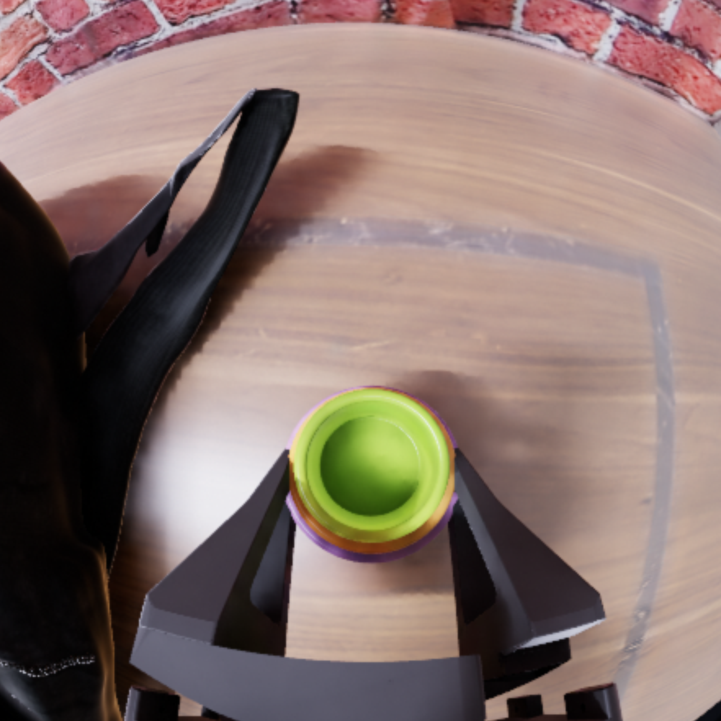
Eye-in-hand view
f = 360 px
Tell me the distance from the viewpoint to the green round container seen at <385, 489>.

140 mm

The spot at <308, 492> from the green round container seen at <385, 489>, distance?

42 mm

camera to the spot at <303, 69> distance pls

233 mm

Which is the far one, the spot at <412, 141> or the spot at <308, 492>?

The spot at <412, 141>

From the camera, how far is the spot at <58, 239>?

158 mm

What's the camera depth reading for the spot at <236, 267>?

199 mm

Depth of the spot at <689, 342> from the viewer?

185 mm

